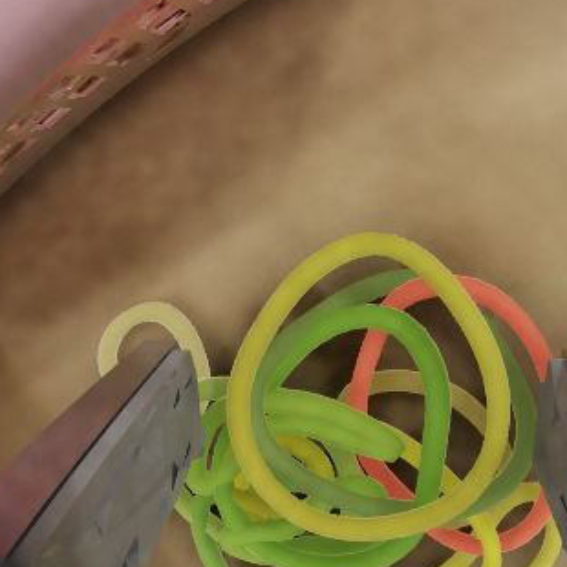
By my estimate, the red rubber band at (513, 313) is 6.7 centimetres from the camera.
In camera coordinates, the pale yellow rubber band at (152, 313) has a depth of 8.0 centimetres.
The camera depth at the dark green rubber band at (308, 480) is 7.3 centimetres.
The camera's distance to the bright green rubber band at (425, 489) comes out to 6.5 centimetres.
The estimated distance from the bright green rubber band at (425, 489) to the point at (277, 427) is 2.1 centimetres.
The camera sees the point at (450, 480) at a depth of 7.2 centimetres.
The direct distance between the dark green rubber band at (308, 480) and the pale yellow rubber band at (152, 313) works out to 3.1 centimetres.
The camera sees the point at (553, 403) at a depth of 5.8 centimetres.
